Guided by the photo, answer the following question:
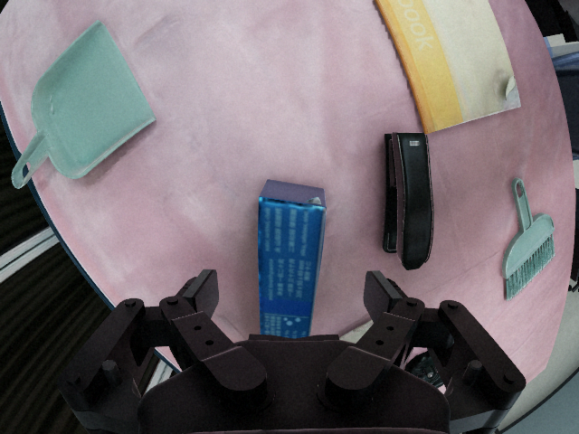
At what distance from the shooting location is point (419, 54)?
19.0 cm

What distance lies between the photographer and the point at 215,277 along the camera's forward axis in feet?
0.458

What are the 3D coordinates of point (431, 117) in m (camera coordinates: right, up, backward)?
(0.136, 0.095, -0.211)

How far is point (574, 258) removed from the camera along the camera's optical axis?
308 mm

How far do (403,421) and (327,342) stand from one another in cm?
3.8

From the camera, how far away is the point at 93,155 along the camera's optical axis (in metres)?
0.224

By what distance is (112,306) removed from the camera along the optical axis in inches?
11.72

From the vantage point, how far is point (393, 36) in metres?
0.186

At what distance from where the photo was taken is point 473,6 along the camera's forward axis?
16.4cm

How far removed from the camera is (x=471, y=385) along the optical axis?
0.180 ft

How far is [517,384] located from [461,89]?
0.852 ft

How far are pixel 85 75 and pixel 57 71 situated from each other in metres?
0.043

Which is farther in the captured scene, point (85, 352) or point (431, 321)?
point (431, 321)

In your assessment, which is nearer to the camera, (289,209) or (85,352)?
(85,352)

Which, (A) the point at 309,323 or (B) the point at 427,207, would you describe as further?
(A) the point at 309,323

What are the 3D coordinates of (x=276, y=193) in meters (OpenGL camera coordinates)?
(-0.010, 0.018, -0.205)

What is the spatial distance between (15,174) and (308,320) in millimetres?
389
